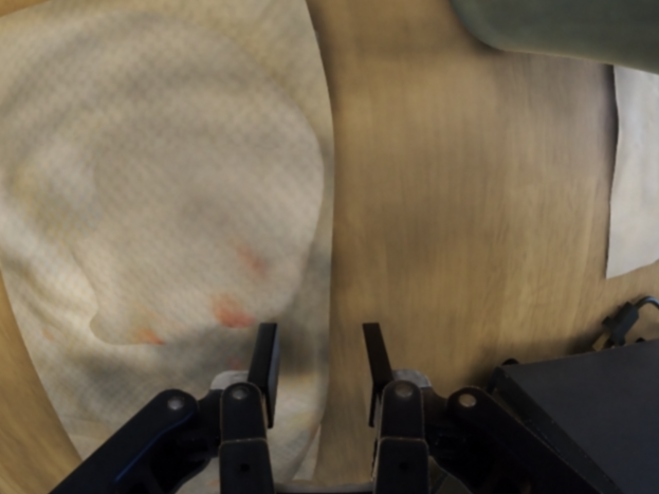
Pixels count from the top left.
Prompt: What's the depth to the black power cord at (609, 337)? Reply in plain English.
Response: The depth is 19.6cm.

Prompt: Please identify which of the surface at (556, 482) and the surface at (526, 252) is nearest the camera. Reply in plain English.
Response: The surface at (556, 482) is closer.

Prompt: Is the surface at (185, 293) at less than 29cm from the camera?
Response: Yes

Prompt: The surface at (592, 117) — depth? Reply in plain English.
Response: Looks like 14.8cm.

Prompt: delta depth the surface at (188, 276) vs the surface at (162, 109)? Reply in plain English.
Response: Close to 2.2cm.

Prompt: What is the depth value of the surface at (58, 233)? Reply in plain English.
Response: 11.9cm.

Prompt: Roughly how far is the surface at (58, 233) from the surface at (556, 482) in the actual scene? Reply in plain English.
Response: Roughly 18.5cm in a straight line.

